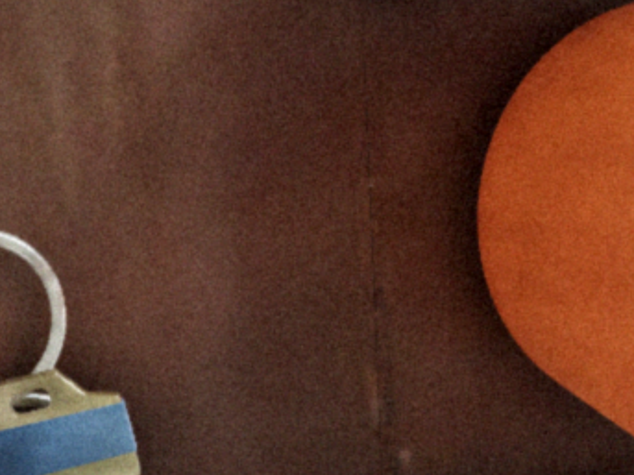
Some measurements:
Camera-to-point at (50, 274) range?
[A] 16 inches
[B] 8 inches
B
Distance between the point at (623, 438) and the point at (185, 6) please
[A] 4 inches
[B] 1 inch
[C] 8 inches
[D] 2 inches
A
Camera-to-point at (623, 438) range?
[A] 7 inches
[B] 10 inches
B
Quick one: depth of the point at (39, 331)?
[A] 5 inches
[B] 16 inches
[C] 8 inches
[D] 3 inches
C
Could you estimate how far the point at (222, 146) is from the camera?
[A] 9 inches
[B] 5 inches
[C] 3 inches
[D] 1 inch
A
